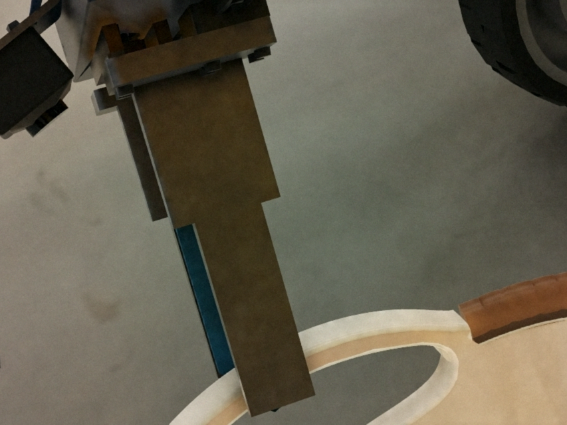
### how far away is the surface at 430,359 from the camera in this shot
Give it in millimeters.
The depth is 510 mm.

### Tell me how far into the scene the surface at 55,352 sits, measured from the camera. Give it in millimeters.
Approximately 624 mm.

### Estimate the camera's range to the surface at 540,121. Give it in millimeters.
About 643 mm.

### what depth is the surface at 221,222 at
Give it in millimeters.
The camera is 254 mm from the surface at 221,222.

### The surface at 276,101 to the surface at 221,222, how far (millimeters)?
It comes to 540 mm.

